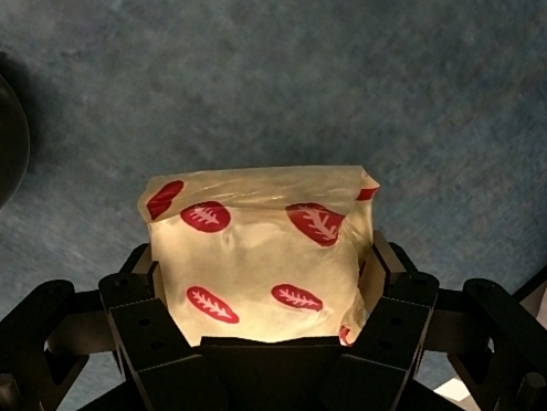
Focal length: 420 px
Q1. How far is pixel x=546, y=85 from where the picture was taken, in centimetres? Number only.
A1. 19.3

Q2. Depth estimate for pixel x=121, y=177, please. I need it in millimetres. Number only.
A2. 208

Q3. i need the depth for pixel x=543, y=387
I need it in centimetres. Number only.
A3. 6.8

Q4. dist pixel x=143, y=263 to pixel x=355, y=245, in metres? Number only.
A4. 0.066

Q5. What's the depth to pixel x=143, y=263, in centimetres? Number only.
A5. 12.3

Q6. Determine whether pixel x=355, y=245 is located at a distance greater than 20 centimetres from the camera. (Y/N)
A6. N.

